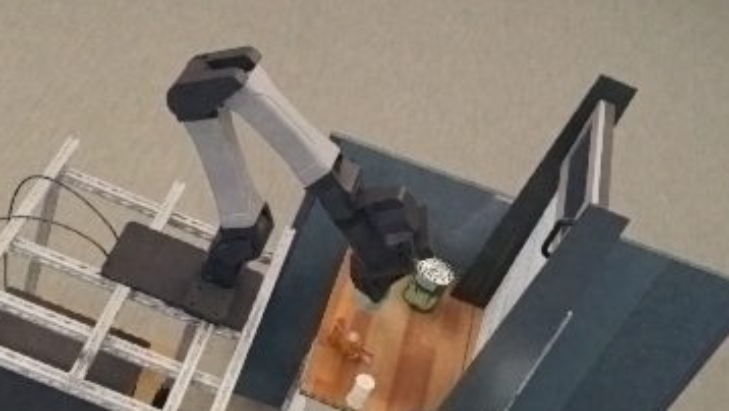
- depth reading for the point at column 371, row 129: 3.4 metres
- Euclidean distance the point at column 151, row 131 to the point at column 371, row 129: 0.6 metres
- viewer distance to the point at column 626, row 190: 3.6 metres
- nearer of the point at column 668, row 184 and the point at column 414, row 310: the point at column 414, row 310
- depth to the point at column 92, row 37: 3.2 metres
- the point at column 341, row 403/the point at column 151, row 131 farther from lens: the point at column 151, row 131
